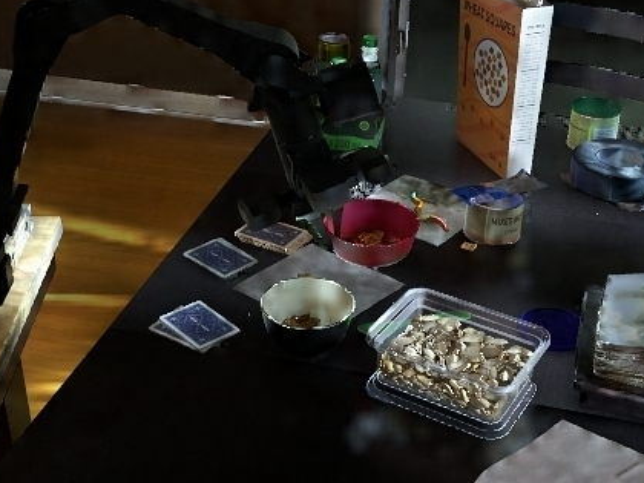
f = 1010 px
[request] Report the depth value at the orange box at [508, 57]. Roughly is fine.
[reply] Roughly 1.6 m.
[request] which one is more distant the pink bowl at [376, 216] or the white napkin at [618, 480]
[reply] Looks like the pink bowl.
[request] Let me know whether the surface at [103, 431] is farther from the camera than 0.5 m.
[reply] Yes
[request] How far back from the lens is the surface at [284, 75]? Roughly is fine.
[reply] It's roughly 1.1 m from the lens.
[request] What is the direct line distance between the white napkin at [618, 480] and the orange box at [508, 57]? Roughly is fine.
[reply] The distance is about 0.7 m.
[request] Tell me the distance between the camera and the surface at [186, 316]. Roughly is fine.
[reply] 1.3 m.
[request] For the surface at [569, 82] and the surface at [552, 163], which is farther from the camera?
[reply] Probably the surface at [569, 82].
[request] Looking at this photo, what's the depth of the surface at [235, 446]? Roughly is fine.
[reply] Roughly 1.1 m.
